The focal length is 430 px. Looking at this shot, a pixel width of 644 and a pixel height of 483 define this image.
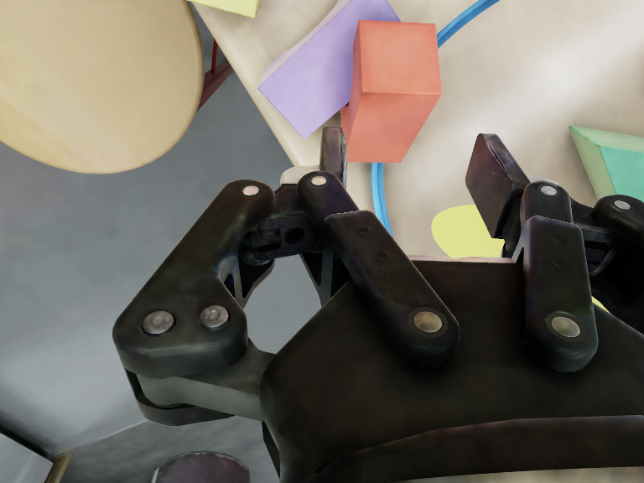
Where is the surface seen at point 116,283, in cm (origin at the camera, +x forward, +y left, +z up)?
(159.6, 74.5, -15.1)

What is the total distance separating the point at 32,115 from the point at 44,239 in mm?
1058

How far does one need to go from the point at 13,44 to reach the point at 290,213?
60.3cm

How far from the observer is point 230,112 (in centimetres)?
127.3

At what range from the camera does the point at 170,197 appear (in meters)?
1.415

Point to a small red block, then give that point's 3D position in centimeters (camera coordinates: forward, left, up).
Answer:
[400,71], at (19.2, -3.5, 7.6)

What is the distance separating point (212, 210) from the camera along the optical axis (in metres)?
0.107

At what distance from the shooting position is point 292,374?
0.075 metres

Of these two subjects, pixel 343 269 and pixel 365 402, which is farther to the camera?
pixel 343 269

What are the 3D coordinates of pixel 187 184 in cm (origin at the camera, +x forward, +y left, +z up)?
(139.4, 42.9, 18.0)

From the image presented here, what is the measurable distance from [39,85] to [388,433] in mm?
661

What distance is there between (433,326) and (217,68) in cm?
112.9

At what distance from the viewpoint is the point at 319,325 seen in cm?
8.4

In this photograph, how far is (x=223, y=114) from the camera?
127.5cm

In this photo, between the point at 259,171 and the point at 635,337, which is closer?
the point at 635,337

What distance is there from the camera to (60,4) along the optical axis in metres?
0.515

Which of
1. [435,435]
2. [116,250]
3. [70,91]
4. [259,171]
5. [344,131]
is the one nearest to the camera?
[435,435]

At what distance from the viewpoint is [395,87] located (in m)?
0.190
